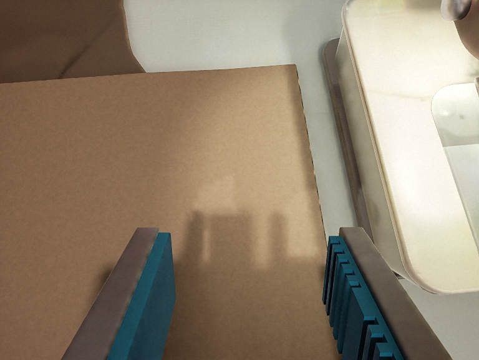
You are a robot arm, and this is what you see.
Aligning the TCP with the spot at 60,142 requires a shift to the left.
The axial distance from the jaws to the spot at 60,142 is 167 mm.
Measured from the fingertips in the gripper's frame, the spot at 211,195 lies 21 mm left, 45 mm down and 143 mm forward.
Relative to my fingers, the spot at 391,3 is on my right.
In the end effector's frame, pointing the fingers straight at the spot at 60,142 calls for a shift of 129 mm left and 14 mm down.
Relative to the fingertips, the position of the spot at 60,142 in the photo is higher.
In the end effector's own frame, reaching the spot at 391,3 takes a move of 89 mm right, 74 mm up and 162 mm forward.
